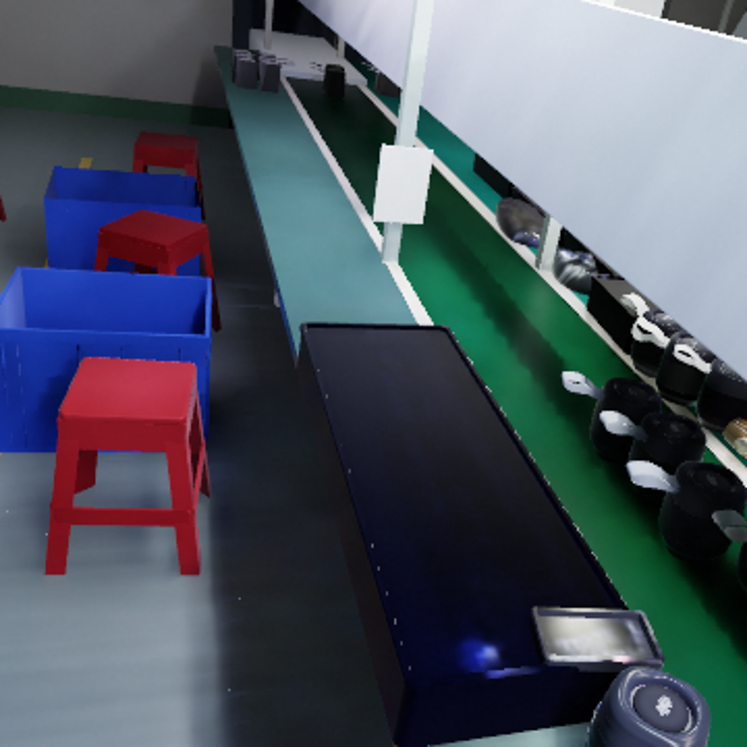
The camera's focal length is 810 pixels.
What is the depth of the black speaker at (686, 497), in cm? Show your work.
Real size ≈ 16.0 cm
Endpoints: (686, 463), (686, 562)
Apparent size = 562 − 463 = 99 px
Depth = focal length × real size / apparent size = 810 × 16.0 / 99 = 130.9 cm
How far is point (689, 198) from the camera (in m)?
1.184
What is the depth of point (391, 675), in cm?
94.1
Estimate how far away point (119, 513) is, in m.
2.026
